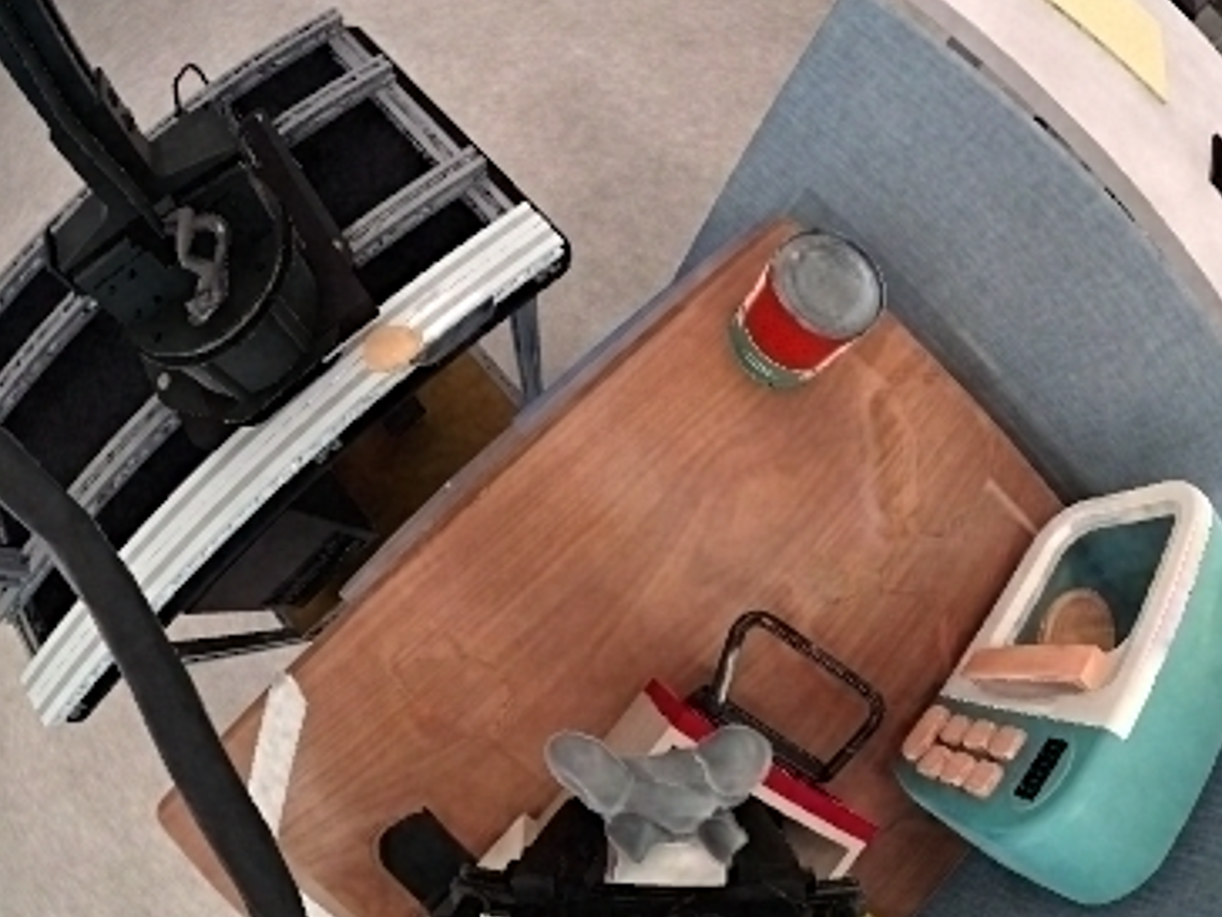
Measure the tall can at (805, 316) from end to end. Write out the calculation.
Real span ≈ 9.8 cm
Edges: (762, 382), (856, 242)
Span in pixels = √((856 - 762)² + (382 - 242)²) = 169 px
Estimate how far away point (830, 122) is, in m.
0.377
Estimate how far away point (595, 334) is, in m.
1.057
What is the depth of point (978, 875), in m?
0.279
